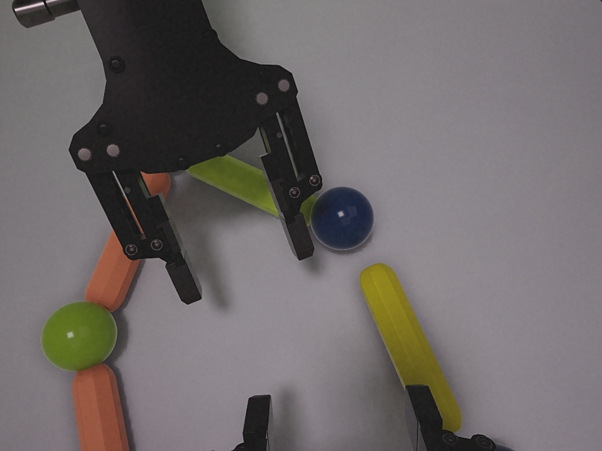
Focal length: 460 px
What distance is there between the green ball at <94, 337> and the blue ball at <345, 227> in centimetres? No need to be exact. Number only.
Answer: 13
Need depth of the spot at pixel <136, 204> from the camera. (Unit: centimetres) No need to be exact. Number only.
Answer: 18
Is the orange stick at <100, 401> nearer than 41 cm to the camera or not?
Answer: yes
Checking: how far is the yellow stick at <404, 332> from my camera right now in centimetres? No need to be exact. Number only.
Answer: 22
